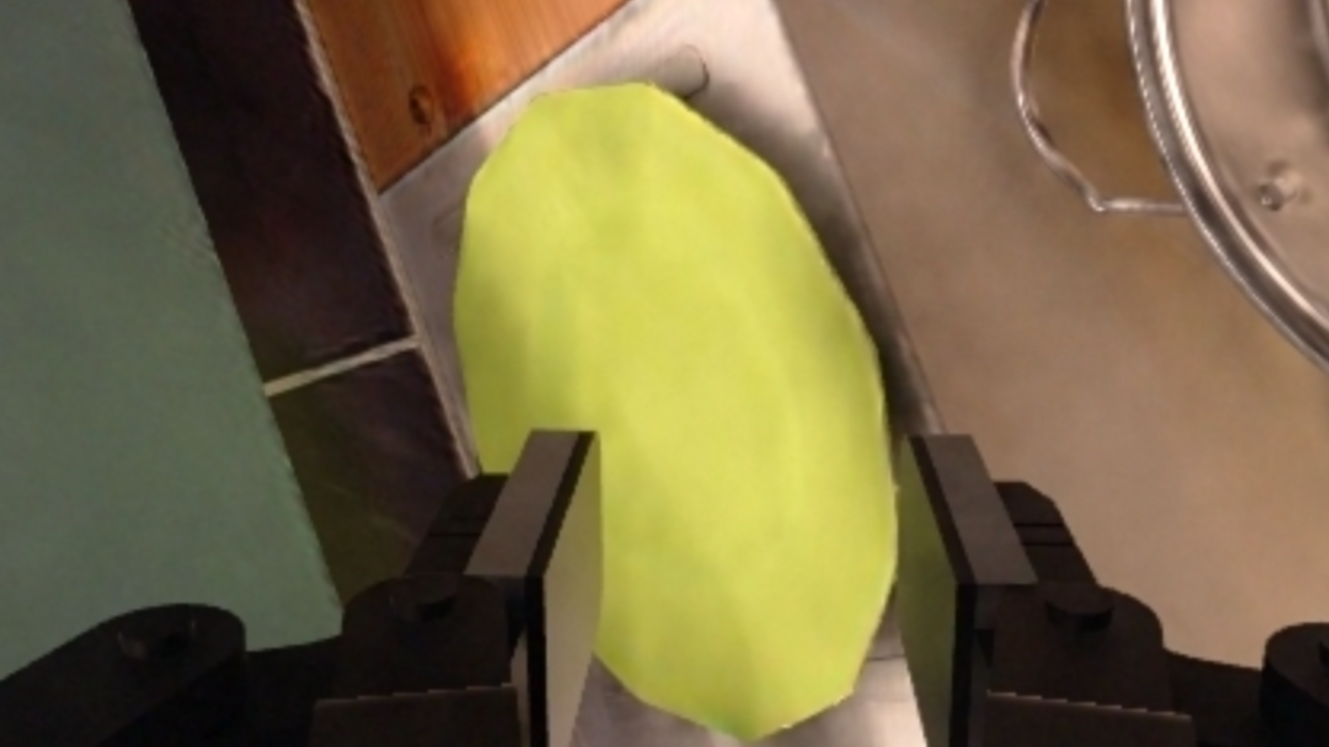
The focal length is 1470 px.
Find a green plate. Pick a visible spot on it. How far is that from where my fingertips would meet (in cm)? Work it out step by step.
Where the fingertips would meet: at (749, 542), depth ≈ 15.0 cm
Green plate: at (586, 212), depth ≈ 22.3 cm
Ahead = object depth - fingertip depth = 22.3 - 15.0 = 7.3 cm
Right of the fingertips ≈ -2.3 cm
Down from the fingertips ≈ -3.6 cm
Straight-line distance = √(ahead² + right² + down²) = √(7.3² + (-2.3)² + (-3.6)²) = 8.5 cm
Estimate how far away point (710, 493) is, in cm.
22.1
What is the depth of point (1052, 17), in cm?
23.4
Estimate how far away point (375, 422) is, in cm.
26.9
